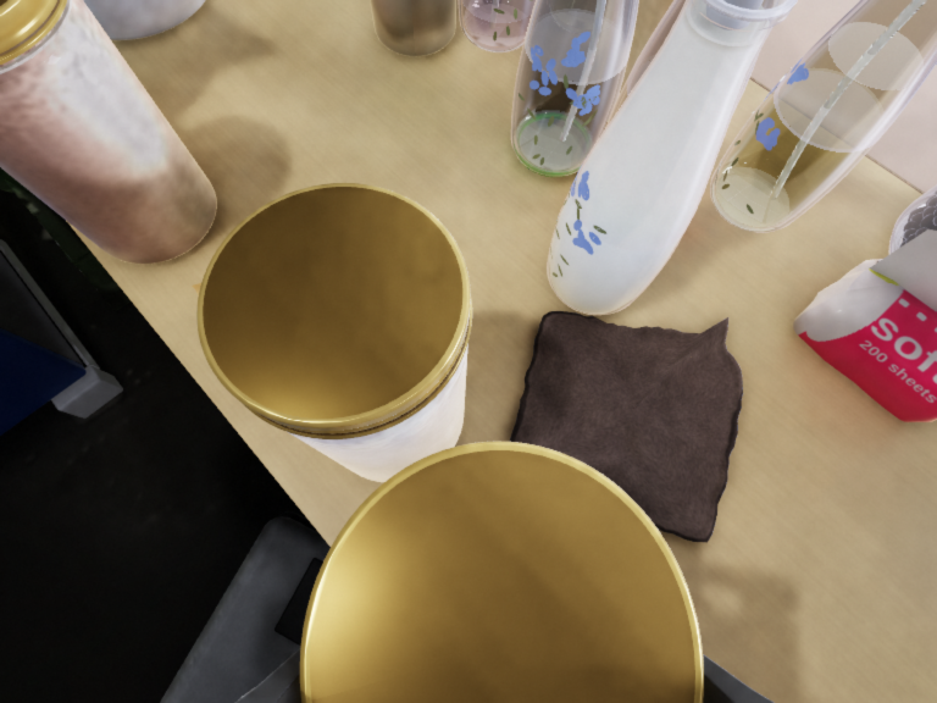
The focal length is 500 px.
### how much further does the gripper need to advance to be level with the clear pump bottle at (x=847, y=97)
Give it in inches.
Approximately 6.9 inches

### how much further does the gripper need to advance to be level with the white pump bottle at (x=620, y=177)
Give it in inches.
Approximately 5.1 inches

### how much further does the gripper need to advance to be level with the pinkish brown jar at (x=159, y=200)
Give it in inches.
Approximately 8.3 inches

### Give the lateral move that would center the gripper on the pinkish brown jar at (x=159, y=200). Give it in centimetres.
Left: 20.2 centimetres

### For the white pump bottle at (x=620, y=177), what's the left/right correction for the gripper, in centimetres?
Right: 6.4 centimetres

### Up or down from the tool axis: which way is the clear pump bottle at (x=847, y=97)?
Up

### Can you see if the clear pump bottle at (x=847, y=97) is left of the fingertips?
Nope

